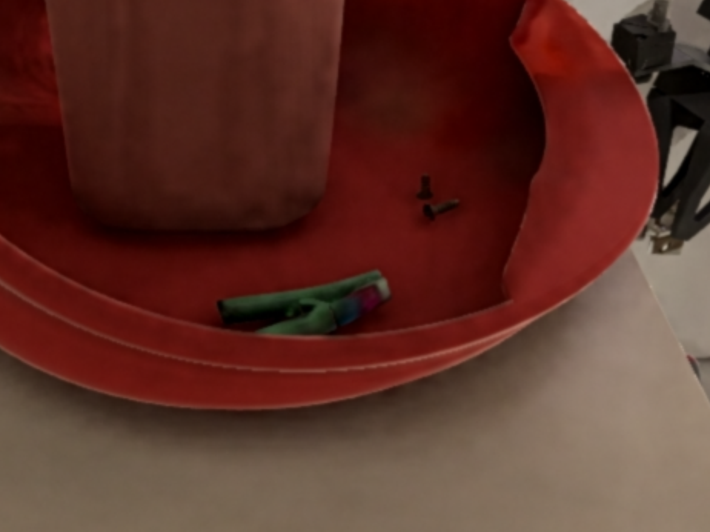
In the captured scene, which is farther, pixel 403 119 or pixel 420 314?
pixel 403 119

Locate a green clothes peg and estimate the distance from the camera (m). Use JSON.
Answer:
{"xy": [318, 311], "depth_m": 0.477}

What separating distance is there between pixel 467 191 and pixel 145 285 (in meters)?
0.145

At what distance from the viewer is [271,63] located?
504 mm

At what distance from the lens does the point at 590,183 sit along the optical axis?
1.636ft

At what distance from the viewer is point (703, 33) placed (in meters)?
1.223

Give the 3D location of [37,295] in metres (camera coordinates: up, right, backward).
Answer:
(-0.010, -0.103, -0.426)

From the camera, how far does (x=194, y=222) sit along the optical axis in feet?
1.701

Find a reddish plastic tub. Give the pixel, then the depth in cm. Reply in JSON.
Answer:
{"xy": [151, 59], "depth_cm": 49.6}

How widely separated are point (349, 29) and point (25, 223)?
0.194m

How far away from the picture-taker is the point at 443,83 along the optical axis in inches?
23.96

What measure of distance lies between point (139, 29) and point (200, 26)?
23 millimetres

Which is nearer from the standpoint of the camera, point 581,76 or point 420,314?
point 420,314

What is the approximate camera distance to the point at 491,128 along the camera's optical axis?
0.585m

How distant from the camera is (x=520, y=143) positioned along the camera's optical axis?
57.4cm

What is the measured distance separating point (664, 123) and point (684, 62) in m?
0.064

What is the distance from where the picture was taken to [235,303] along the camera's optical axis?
0.477 meters

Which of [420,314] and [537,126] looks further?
[537,126]

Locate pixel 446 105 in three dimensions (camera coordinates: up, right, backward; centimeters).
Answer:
(7.3, 4.1, -60.1)
